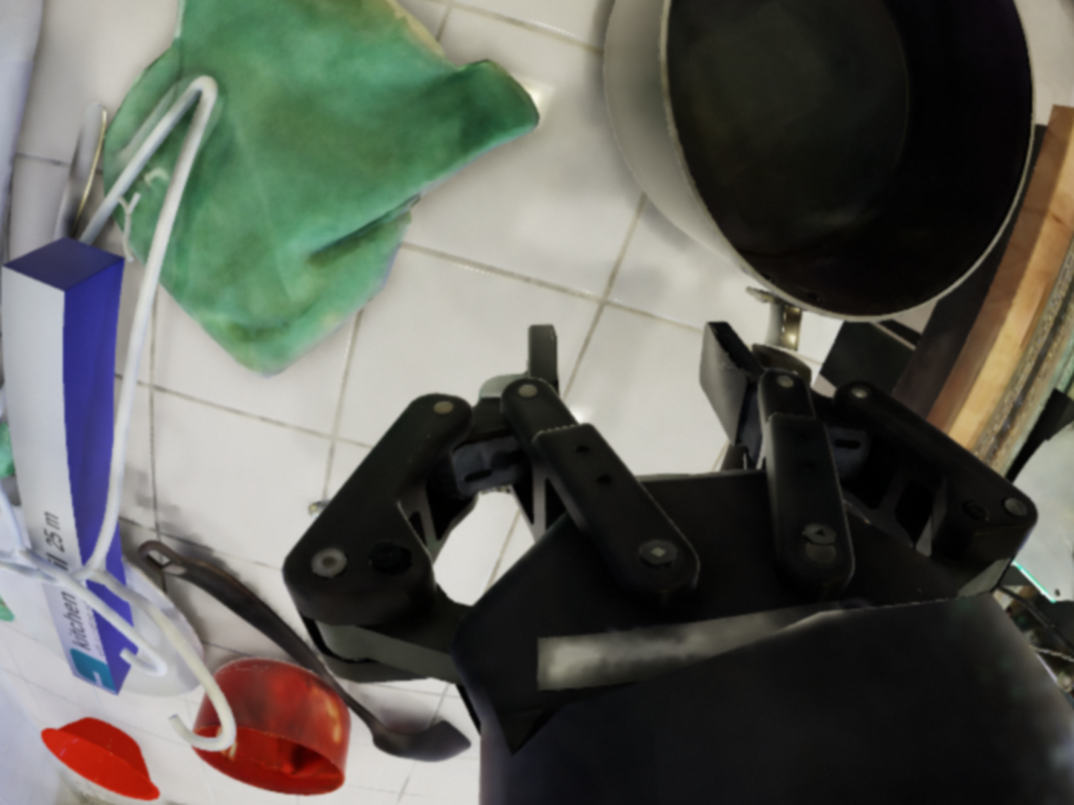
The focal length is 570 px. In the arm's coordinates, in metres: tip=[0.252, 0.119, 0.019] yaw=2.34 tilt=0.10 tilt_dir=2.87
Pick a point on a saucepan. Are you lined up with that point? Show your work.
Saucepan: at (872, 167)
Where the gripper would land: (572, 263)
Gap right in the image ~ 0.164 m
Gap up in the image ~ 0.054 m
Image right, in the arm's axes = (cos(yaw), sin(yaw)) = (cos(2.34), sin(2.34)) = (-0.696, 0.718)
Image up, in the arm's axes = (-sin(yaw), cos(yaw)) = (-0.718, -0.696)
Move = gap right * image right + gap up * image up = 0.164 * (-0.696, 0.718) + 0.054 * (-0.718, -0.696) = (-0.153, 0.080) m
Target = tip + move = (0.252, 0.119) + (-0.153, 0.080) = (0.099, 0.199) m
Distance to move = sqrt((-0.153)**2 + 0.080**2) = 0.173 m
Lined up (within 0.02 m)? 0.173 >= 0.02, so no
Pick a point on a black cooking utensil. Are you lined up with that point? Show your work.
Black cooking utensil: at (407, 744)
Where the gripper would land: (572, 263)
Gap right in the image ~ -0.128 m
Gap up in the image ~ -0.361 m
Image right, in the arm's axes = (cos(yaw), sin(yaw)) = (cos(2.34), sin(2.34)) = (-0.696, 0.718)
Image up, in the arm's axes = (-sin(yaw), cos(yaw)) = (-0.718, -0.696)
Move = gap right * image right + gap up * image up = -0.128 * (-0.696, 0.718) + (-0.361) * (-0.718, -0.696) = (0.348, 0.159) m
Target = tip + move = (0.252, 0.119) + (0.348, 0.159) = (0.600, 0.278) m
Distance to move = sqrt(0.348**2 + 0.159**2) = 0.383 m
Lined up (within 0.02 m)? 0.383 >= 0.02, so no
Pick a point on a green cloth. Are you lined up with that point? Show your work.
Green cloth: at (284, 203)
Where the gripper would land: (572, 263)
Gap right in the image ~ -0.126 m
Gap up in the image ~ 0.040 m
Image right, in the arm's axes = (cos(yaw), sin(yaw)) = (cos(2.34), sin(2.34)) = (-0.696, 0.718)
Image up, in the arm's axes = (-sin(yaw), cos(yaw)) = (-0.718, -0.696)
Move = gap right * image right + gap up * image up = -0.126 * (-0.696, 0.718) + 0.040 * (-0.718, -0.696) = (0.059, -0.118) m
Target = tip + move = (0.252, 0.119) + (0.059, -0.118) = (0.311, 0.001) m
Distance to move = sqrt(0.059**2 + (-0.118)**2) = 0.132 m
Lined up (within 0.02 m)? 0.132 >= 0.02, so no
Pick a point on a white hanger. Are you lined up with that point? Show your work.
White hanger: at (143, 308)
Where the gripper would land: (572, 263)
Gap right in the image ~ -0.189 m
Gap up in the image ~ 0.008 m, ignoring height (the point only appears below the landing spot because of the viewpoint)
Image right, in the arm's axes = (cos(yaw), sin(yaw)) = (cos(2.34), sin(2.34)) = (-0.696, 0.718)
Image up, in the arm's axes = (-sin(yaw), cos(yaw)) = (-0.718, -0.696)
Move = gap right * image right + gap up * image up = -0.189 * (-0.696, 0.718) + 0.008 * (-0.718, -0.696) = (0.126, -0.141) m
Target = tip + move = (0.252, 0.119) + (0.126, -0.141) = (0.378, -0.022) m
Distance to move = sqrt(0.126**2 + (-0.141)**2) = 0.189 m
Lined up (within 0.02 m)? 0.189 >= 0.02, so no
